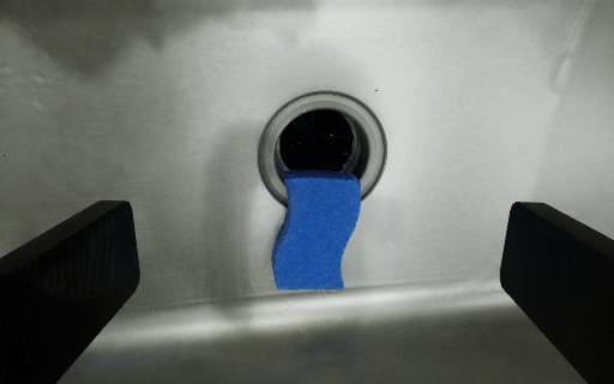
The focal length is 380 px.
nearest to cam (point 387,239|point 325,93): point 325,93
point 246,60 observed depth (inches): 12.0
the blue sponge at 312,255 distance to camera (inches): 13.9
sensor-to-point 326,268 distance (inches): 14.2
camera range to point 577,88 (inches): 13.4
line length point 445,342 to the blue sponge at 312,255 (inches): 6.7
